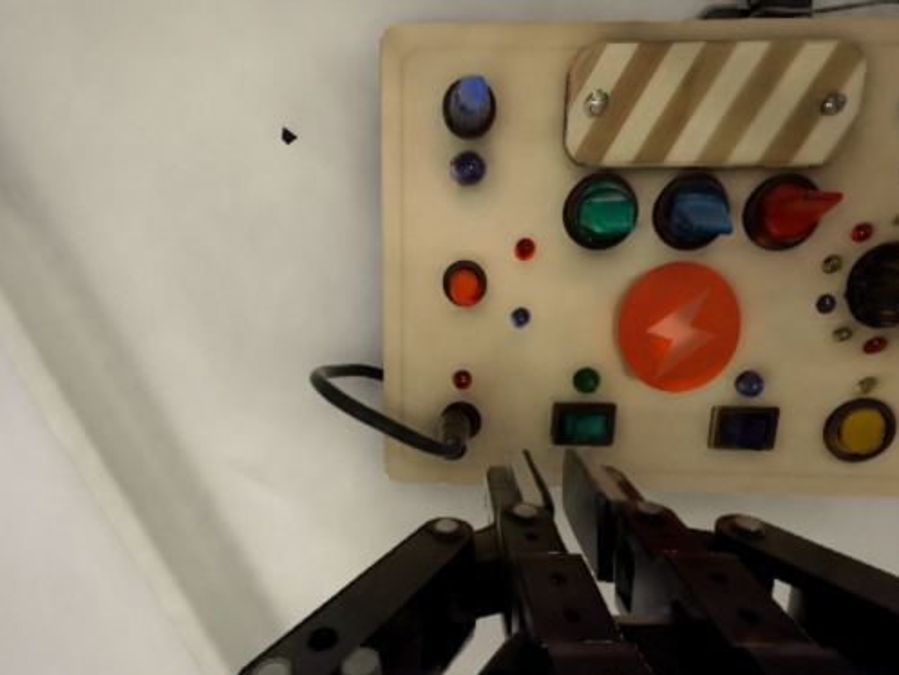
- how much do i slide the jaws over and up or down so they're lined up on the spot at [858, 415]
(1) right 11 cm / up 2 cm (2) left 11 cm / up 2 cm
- 1
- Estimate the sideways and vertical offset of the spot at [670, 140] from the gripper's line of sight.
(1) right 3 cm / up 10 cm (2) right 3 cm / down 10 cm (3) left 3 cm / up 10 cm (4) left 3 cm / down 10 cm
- 1
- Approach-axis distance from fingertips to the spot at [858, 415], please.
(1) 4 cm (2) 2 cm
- 2
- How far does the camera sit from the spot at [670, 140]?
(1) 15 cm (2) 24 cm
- 1
